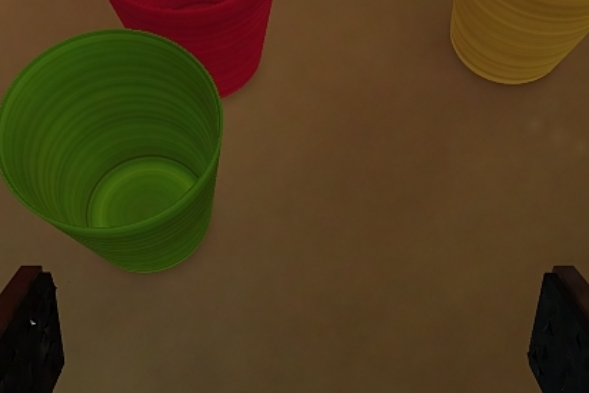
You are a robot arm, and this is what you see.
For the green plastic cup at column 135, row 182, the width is 7.8 centimetres.
